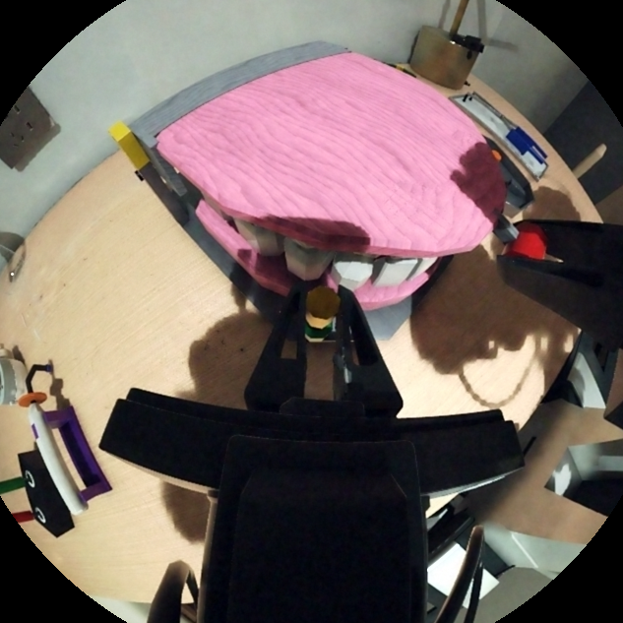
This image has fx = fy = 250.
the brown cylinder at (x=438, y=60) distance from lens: 234mm.
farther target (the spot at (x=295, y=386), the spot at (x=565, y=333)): The spot at (x=565, y=333).
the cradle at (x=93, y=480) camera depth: 135mm.
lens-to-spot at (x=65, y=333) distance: 170mm.
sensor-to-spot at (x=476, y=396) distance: 176mm.
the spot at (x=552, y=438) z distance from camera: 157mm.
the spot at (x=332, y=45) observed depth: 124mm.
